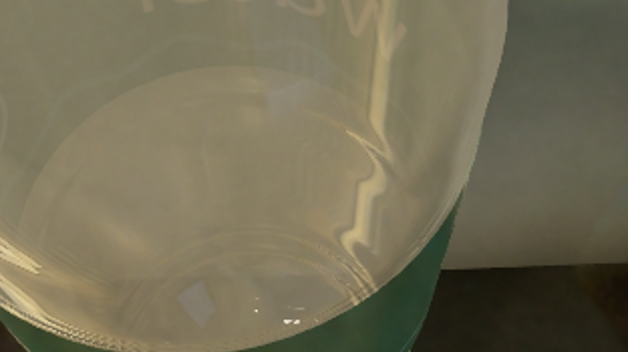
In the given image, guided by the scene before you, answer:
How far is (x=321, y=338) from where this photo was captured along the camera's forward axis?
92 millimetres

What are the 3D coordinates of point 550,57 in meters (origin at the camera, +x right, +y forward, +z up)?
(0.037, 0.156, 0.019)

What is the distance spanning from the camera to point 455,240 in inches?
8.63

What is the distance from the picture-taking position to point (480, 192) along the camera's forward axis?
0.650 feet

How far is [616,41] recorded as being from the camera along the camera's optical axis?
0.501ft

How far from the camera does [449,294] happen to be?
23.2 cm

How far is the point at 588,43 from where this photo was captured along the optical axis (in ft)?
0.50

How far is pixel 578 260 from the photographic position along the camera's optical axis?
0.23 meters

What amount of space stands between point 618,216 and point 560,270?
0.091ft

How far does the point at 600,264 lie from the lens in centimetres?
23.5

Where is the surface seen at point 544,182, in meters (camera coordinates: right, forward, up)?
(0.045, 0.195, -0.001)

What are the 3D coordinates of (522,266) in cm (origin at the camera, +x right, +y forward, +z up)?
(4.9, 23.5, -2.1)

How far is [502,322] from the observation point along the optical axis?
0.23 metres
